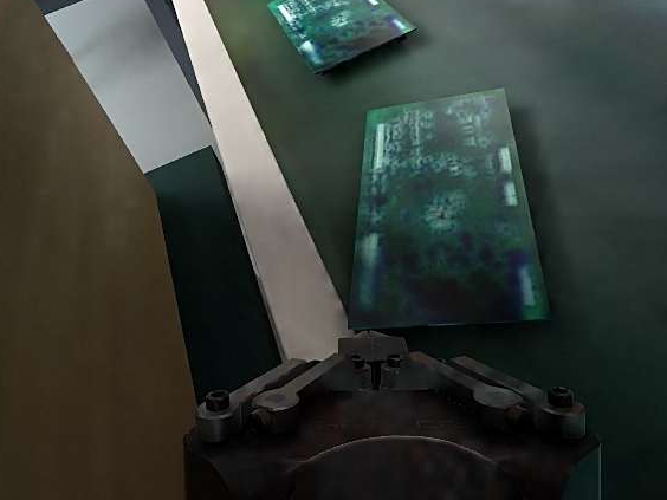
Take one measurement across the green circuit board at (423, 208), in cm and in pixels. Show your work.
Real size ≈ 9.9 cm
Edge pixels: (358, 211), (528, 204)
Size in pixels = sqrt((528 - 358)^2 + (211 - 204)^2) = 170 px
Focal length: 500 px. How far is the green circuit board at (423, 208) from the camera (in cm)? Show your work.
Depth = focal length * real size / size in pixels = 500 * 9.9 / 170 = 29.1 cm
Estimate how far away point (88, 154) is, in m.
0.295
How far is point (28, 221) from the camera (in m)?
0.197
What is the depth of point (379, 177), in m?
0.326
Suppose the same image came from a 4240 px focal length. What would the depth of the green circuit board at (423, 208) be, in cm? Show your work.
Depth = focal length * real size / size in pixels = 4240 * 9.9 / 170 = 246.9 cm
